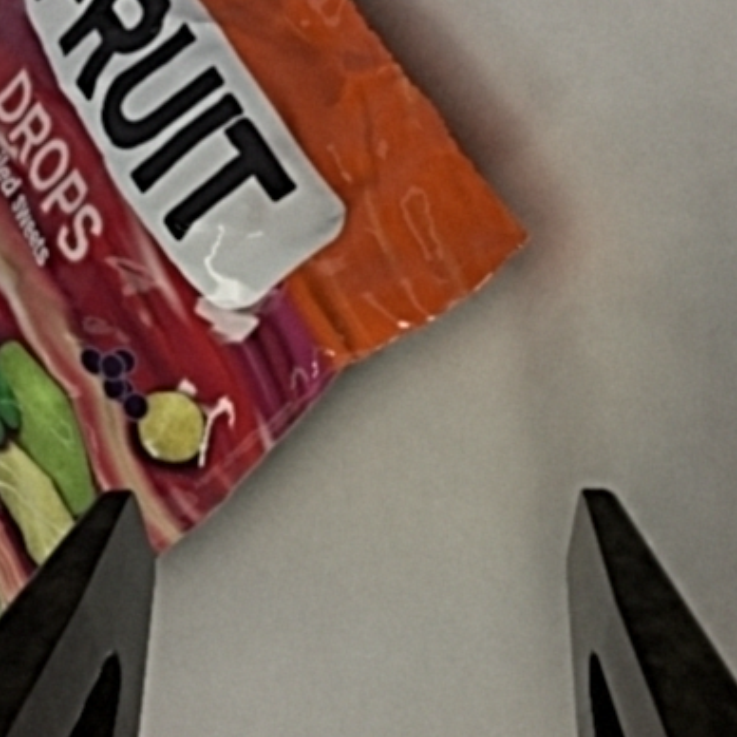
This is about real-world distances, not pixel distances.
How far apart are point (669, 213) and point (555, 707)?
0.247 feet

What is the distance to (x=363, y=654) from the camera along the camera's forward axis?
0.18 m

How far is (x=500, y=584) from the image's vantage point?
16.1cm

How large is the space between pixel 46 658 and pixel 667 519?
9.3 centimetres

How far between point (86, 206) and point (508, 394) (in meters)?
0.08

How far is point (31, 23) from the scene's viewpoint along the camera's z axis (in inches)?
7.46

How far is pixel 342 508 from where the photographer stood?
0.18 meters

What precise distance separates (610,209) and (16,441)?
11.9 centimetres

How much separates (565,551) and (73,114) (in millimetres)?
113

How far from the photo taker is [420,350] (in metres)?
0.17

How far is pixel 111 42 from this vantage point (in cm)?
17.9

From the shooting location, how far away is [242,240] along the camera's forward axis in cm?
16.3

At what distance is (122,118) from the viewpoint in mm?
174

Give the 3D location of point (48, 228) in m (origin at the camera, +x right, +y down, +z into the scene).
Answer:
(-0.057, -0.025, 0.181)

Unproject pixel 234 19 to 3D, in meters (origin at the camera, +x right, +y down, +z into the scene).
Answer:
(-0.023, -0.060, 0.172)

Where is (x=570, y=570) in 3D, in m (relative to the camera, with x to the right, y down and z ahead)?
(0.021, 0.021, 0.106)

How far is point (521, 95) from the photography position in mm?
160
